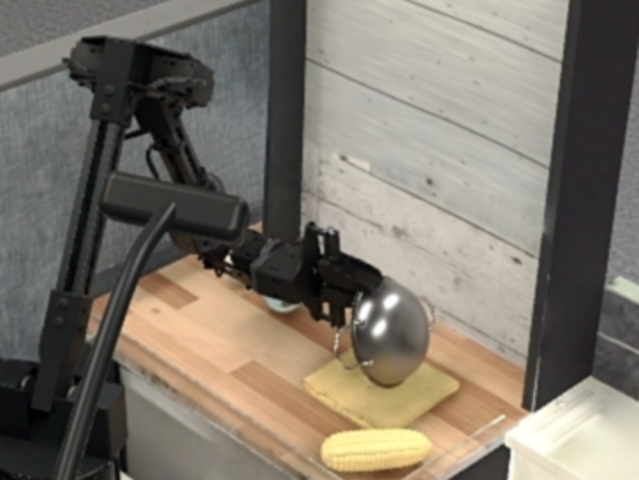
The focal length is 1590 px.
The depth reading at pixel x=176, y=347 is 1.5 meters.
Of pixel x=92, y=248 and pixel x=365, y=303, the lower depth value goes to pixel x=92, y=248.
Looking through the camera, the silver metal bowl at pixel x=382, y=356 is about 1.3 meters away.
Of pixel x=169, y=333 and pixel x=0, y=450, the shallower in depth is pixel x=0, y=450.
